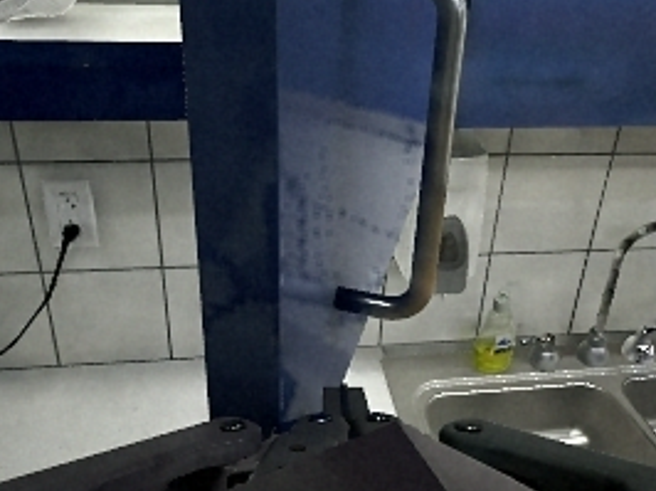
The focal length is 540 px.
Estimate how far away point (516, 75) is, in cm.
50.8
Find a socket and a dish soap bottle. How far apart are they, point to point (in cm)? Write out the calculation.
Socket: at (77, 206), depth ≈ 88.1 cm
Dish soap bottle: at (496, 329), depth ≈ 98.0 cm
Difference in the image plane ≈ 74.6 cm
Depth difference = 98.0 − 88.1 = 9.9 cm
Distance = √(difference in the image plane² + depth difference²) = √(74.6² + 9.9²) = 75.3 cm
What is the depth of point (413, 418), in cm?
91.3
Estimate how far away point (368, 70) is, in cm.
17.7
